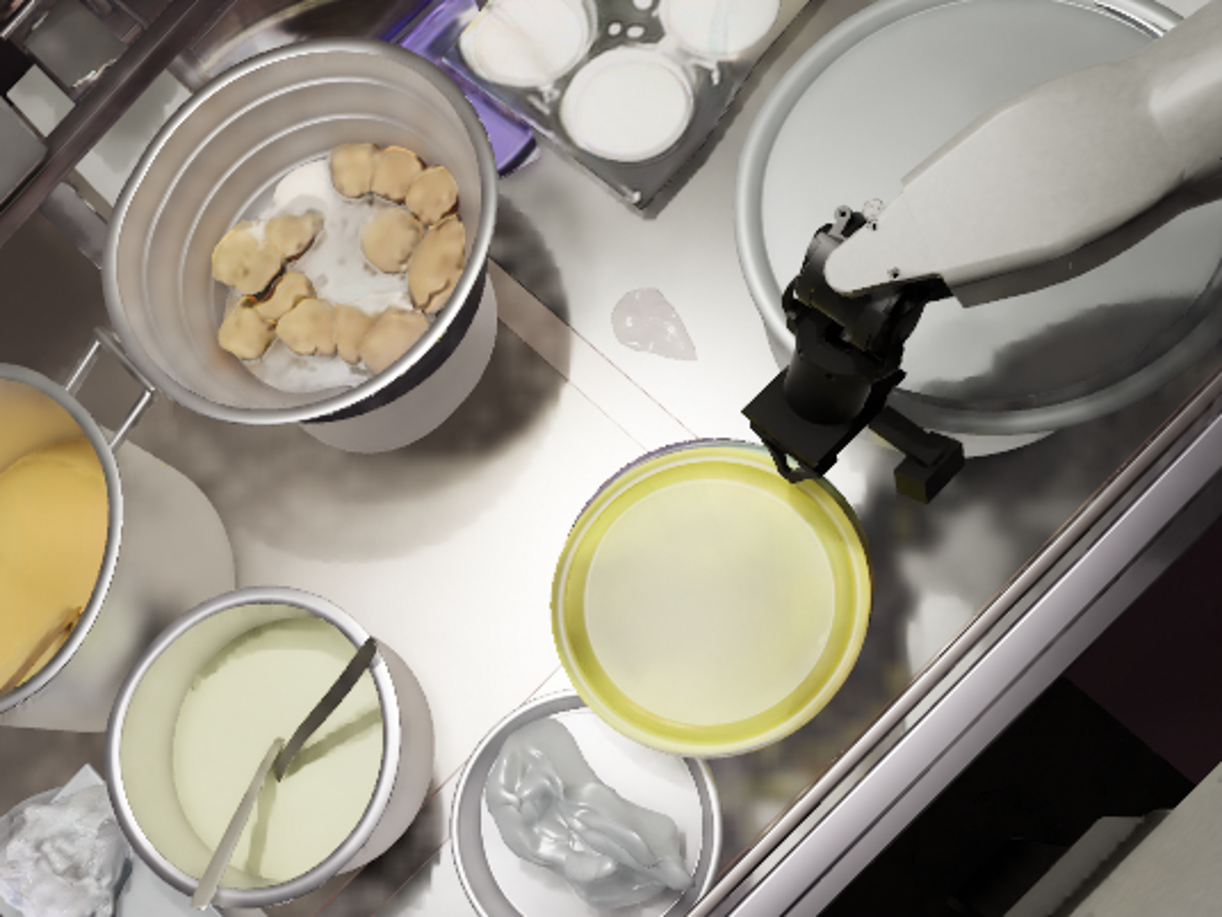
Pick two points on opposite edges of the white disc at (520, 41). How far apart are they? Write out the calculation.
True size: about 11.6 cm
Edge pixels: (474, 41), (583, 41)
Size in the image = 583 - 474 = 109 px
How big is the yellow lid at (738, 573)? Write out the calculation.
True size: about 25.3 cm
Edge pixels: (597, 715), (822, 490)
Size in the image = sqrt((822 - 597)^2 + (715 - 490)^2) = 318 px
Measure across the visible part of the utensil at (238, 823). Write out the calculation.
True size: about 17.3 cm
Edge pixels: (197, 907), (282, 736)
Size in the image = sqrt((282 - 197)^2 + (907 - 736)^2) = 191 px
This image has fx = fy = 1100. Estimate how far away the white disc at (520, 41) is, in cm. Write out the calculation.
Distance from the camera = focal length * true size / size in the image = 1100 * 11.6 / 109 = 117.1 cm
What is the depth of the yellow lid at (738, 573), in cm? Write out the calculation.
Distance from the camera = focal length * true size / size in the image = 1100 * 25.3 / 318 = 87.5 cm
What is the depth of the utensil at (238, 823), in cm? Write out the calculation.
Distance from the camera = focal length * true size / size in the image = 1100 * 17.3 / 191 = 99.6 cm
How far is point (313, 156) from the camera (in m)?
1.033
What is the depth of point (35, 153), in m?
0.974
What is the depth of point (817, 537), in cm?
87.8
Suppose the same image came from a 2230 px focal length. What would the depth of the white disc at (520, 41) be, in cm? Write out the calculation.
Distance from the camera = focal length * true size / size in the image = 2230 * 11.6 / 109 = 237.3 cm
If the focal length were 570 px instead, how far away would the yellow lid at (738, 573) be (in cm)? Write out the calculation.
Distance from the camera = focal length * true size / size in the image = 570 * 25.3 / 318 = 45.3 cm
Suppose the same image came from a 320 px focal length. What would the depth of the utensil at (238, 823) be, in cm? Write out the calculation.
Distance from the camera = focal length * true size / size in the image = 320 * 17.3 / 191 = 29.0 cm
